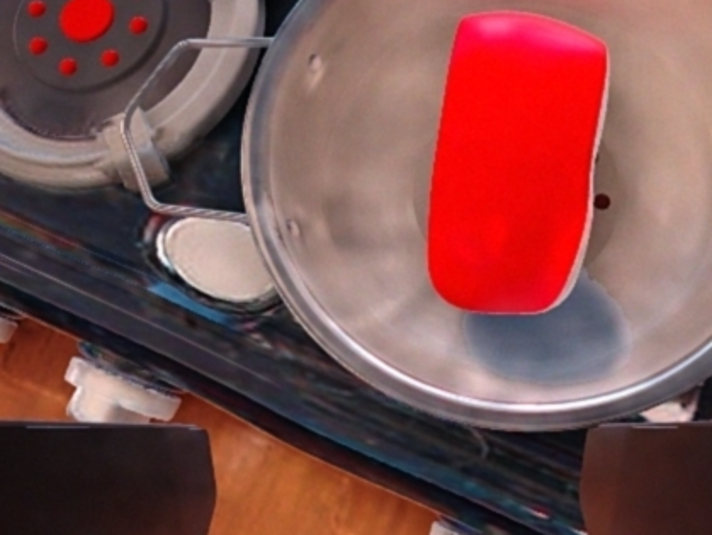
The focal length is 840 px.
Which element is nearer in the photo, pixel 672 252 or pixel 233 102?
pixel 672 252

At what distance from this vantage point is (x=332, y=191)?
0.549ft

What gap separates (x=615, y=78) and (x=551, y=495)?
0.084 metres

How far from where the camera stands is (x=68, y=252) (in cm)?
18.6

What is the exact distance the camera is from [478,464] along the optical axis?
16.0 centimetres

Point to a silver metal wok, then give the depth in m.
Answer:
(678, 43), 0.160 m

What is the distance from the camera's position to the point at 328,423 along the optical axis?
169mm

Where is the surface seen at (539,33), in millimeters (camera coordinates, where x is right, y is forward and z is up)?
(33, 146, 42)

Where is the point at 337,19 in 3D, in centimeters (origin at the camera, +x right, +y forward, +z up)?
(-0.4, 16.2, 4.8)

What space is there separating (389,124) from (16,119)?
8.8 centimetres

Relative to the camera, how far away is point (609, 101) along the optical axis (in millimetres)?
171

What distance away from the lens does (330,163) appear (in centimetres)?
16.8

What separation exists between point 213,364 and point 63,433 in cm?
11.3

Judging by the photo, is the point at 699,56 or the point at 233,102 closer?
the point at 699,56

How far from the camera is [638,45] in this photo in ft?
0.544

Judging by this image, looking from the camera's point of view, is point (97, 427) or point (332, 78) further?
point (332, 78)

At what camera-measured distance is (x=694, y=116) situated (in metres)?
0.161

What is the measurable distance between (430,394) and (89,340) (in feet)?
0.290
